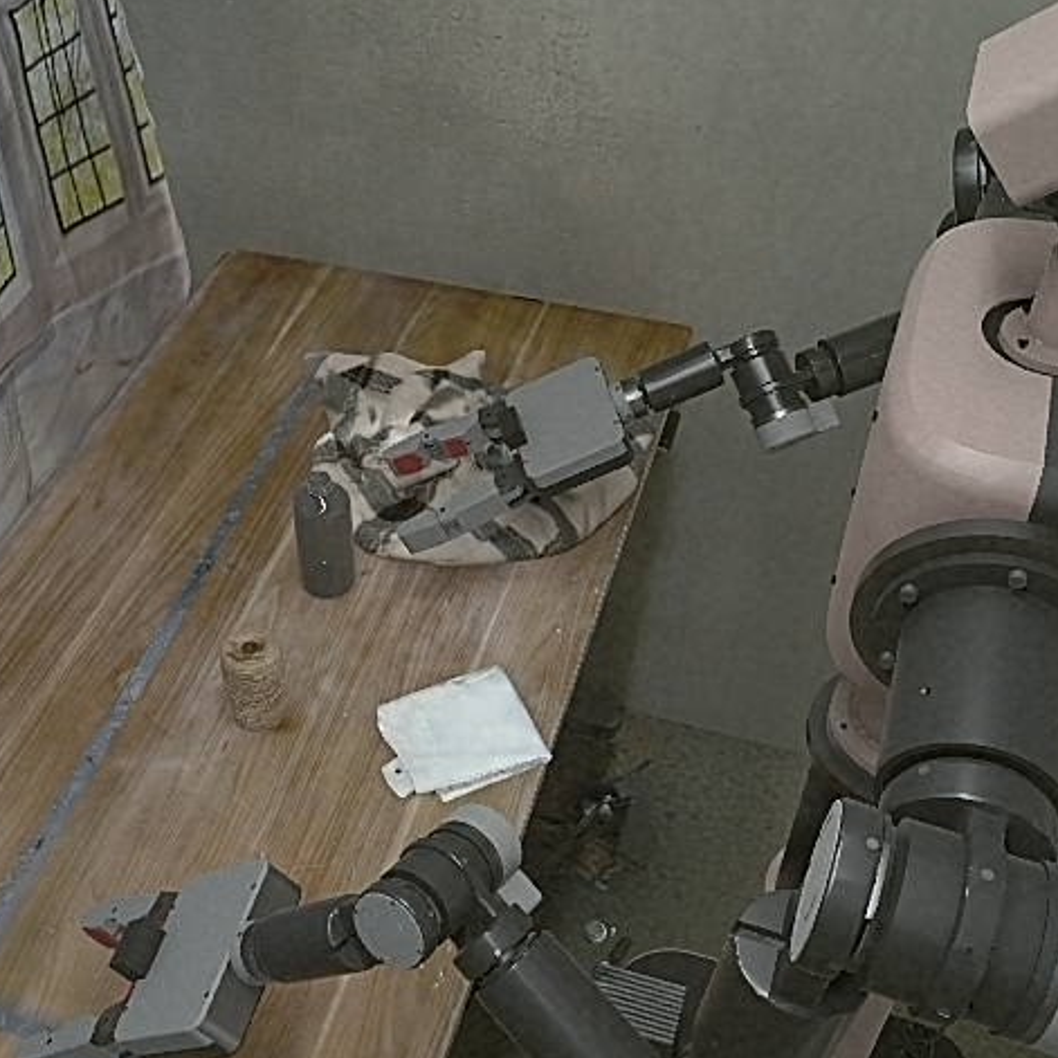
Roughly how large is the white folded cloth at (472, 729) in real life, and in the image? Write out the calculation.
Physical span ≈ 16.4 cm
Opposite edges: (386, 763), (525, 709)
Apparent span = sqrt((525 - 386)^2 + (763 - 709)^2) = 149 px
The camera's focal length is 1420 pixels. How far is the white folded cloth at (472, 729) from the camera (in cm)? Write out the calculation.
Distance = focal length * physical span / apparent span = 1420 * 16.4 / 149 = 156.3 cm
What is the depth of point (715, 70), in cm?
177.1
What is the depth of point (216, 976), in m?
1.01
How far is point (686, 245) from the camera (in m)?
1.95
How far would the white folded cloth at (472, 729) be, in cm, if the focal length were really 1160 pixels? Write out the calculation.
Distance = focal length * physical span / apparent span = 1160 * 16.4 / 149 = 127.7 cm
